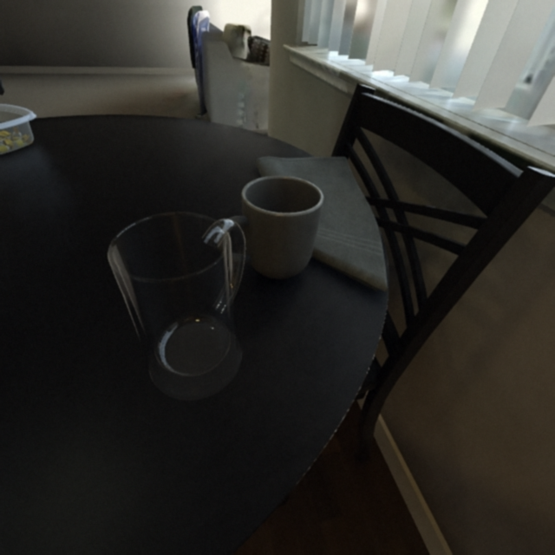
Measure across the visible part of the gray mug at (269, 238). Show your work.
True size ≈ 12.4 cm
Edge pixels: (261, 273), (285, 176)
Apparent size = √((285 - 261)² + (273 - 176)²) = 100 px
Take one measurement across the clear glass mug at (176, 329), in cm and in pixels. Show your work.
True size ≈ 15.8 cm
Edge pixels: (176, 211), (176, 398)
Apparent size = 398 - 211 = 187 px
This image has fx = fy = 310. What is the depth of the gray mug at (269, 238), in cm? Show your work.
Distance from the camera = focal length × true size / apparent size = 310 × 12.4 / 100 = 38.4 cm
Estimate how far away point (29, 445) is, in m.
0.244
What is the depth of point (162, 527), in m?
0.211
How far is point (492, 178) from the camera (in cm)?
39.5
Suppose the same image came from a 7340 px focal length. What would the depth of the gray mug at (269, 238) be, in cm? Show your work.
Distance from the camera = focal length × true size / apparent size = 7340 × 12.4 / 100 = 910.2 cm
